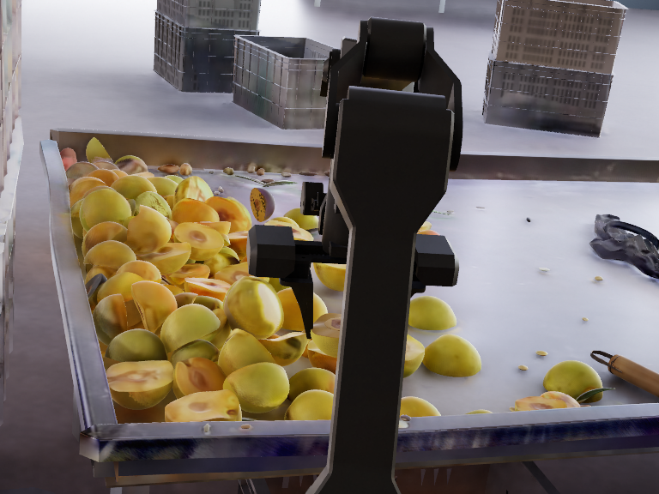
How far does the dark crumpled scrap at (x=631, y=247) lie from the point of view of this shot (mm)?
Roughly 1622 mm

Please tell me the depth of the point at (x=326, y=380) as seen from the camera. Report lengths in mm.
Roughly 1078 mm

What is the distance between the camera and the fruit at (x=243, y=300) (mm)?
Roughly 1128 mm

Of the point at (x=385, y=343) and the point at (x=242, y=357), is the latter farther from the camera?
Yes

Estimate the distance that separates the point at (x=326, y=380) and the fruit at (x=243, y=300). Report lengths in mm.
Roughly 127 mm

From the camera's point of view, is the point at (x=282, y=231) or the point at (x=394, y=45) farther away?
The point at (x=282, y=231)

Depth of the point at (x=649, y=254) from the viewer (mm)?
Roughly 1623 mm

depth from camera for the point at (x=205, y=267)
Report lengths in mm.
Roughly 1331 mm

